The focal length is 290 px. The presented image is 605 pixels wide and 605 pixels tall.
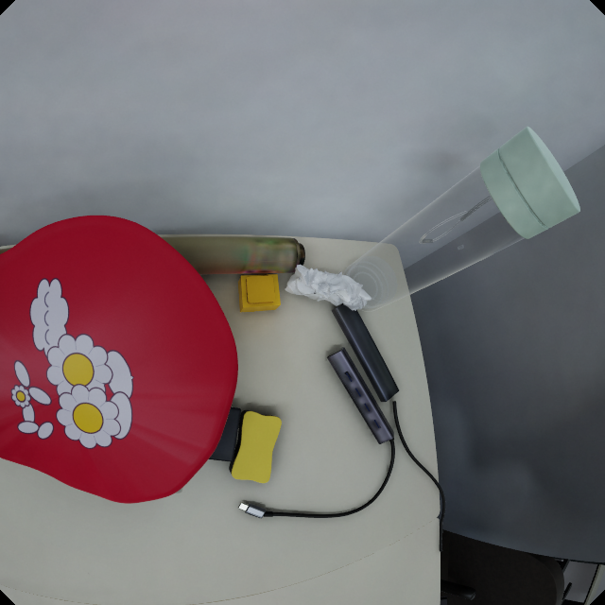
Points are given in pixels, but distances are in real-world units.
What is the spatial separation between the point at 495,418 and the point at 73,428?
512 mm

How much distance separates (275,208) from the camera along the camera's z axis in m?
0.292

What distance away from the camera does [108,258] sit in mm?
145

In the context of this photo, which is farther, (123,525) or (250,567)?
(250,567)

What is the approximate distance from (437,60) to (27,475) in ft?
1.582

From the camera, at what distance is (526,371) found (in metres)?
0.314

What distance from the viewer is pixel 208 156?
0.656ft

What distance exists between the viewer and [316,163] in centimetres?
23.0

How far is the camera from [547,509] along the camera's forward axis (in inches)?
9.16

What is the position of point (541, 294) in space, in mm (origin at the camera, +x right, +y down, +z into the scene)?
(322, -11, 294)

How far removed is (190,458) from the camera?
160mm

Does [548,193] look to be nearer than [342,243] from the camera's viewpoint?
Yes

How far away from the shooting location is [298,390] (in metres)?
0.282

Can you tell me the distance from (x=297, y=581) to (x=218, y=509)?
0.440 feet

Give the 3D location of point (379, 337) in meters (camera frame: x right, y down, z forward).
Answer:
(0.093, 0.043, 0.337)

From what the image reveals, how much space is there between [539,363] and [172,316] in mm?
433

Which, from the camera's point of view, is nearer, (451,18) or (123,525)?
(451,18)
